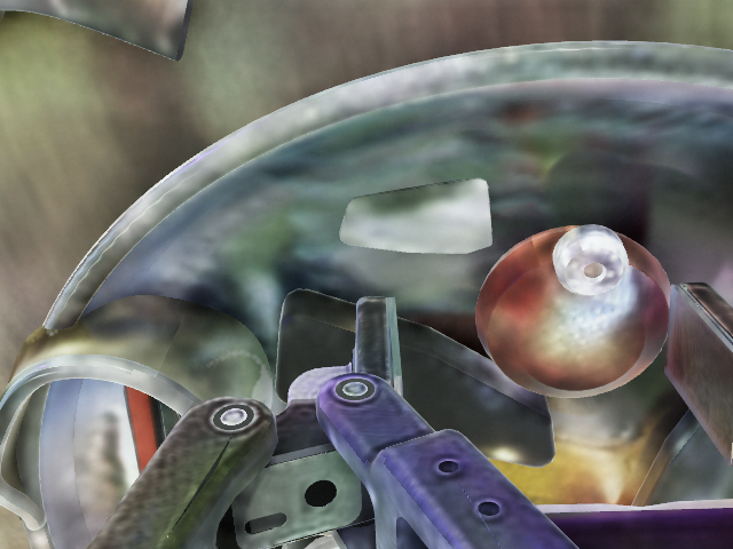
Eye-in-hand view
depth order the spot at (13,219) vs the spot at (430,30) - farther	The spot at (13,219).
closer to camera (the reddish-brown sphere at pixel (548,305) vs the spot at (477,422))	The reddish-brown sphere at pixel (548,305).
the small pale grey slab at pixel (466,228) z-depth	19.1 cm.
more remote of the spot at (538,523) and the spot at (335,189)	The spot at (335,189).
